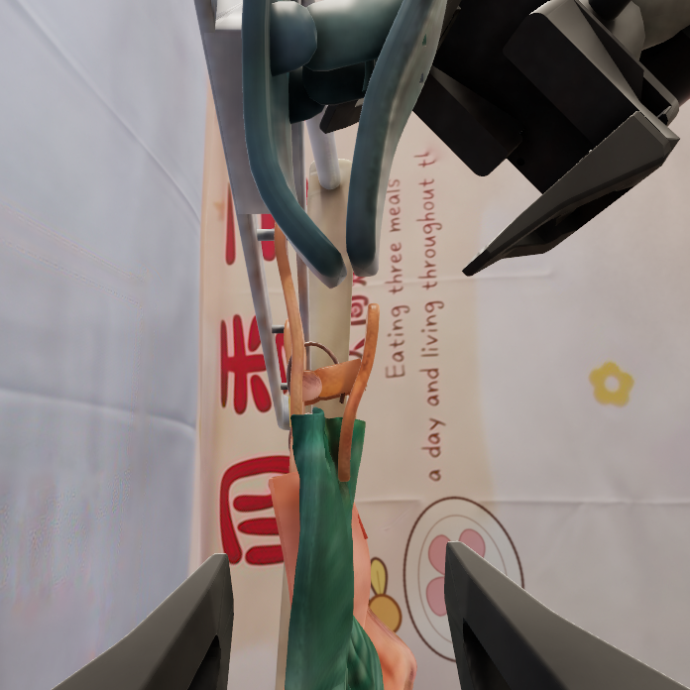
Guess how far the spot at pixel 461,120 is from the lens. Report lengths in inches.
10
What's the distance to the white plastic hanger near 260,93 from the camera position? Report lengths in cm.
6
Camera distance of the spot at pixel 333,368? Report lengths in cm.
15
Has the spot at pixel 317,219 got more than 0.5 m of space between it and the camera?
Nope.
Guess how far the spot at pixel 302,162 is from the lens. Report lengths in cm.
12
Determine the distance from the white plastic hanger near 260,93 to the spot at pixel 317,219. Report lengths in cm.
28
